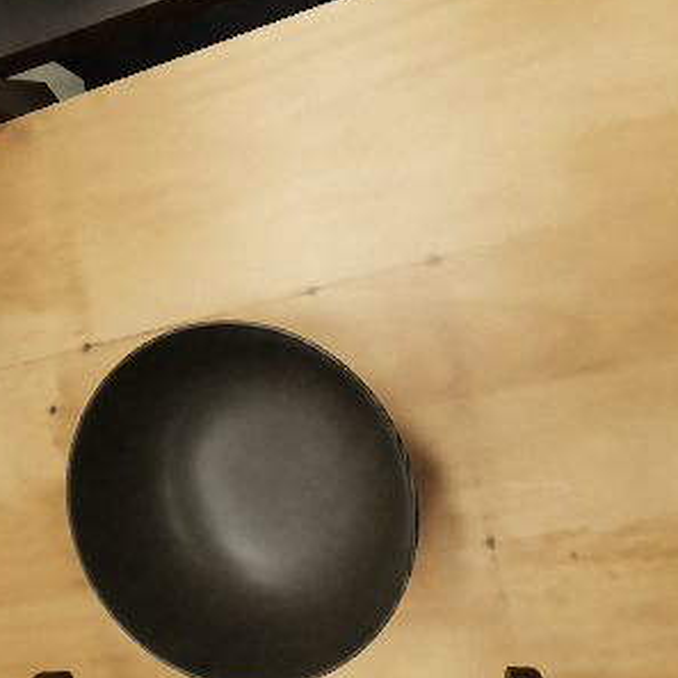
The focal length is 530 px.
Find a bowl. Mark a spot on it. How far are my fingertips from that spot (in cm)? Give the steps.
Where the fingertips would meet: at (298, 669), depth ≈ 11.8 cm
Bowl: at (190, 549), depth ≈ 29.9 cm
Ahead = object depth − fingertip depth = 29.9 − 11.8 = 18.1 cm
Right of the fingertips ≈ -8.7 cm
Down from the fingertips ≈ 3.4 cm
Total distance = √(ahead² + right² + down²) = √(18.1² + (-8.7)² + 3.4²) = 20.4 cm
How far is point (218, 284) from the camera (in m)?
0.304
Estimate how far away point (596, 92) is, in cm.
25.9
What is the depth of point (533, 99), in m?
0.265
